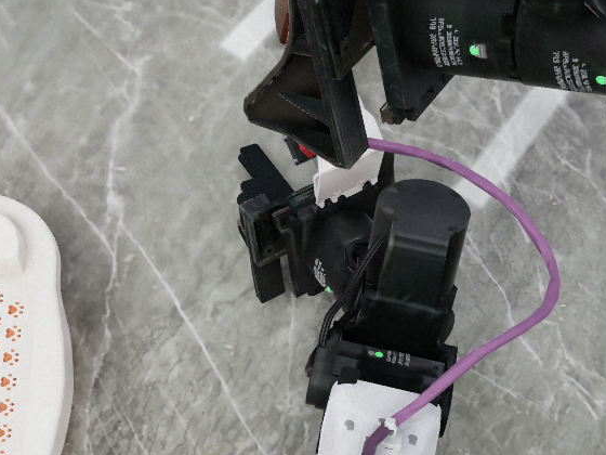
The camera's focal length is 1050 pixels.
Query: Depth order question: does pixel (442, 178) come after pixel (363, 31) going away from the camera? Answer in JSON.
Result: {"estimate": true}
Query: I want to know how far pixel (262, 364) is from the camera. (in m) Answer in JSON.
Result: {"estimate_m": 0.812}
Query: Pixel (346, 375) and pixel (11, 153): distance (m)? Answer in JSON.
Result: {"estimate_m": 0.419}
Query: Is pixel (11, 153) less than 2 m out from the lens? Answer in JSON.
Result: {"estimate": true}
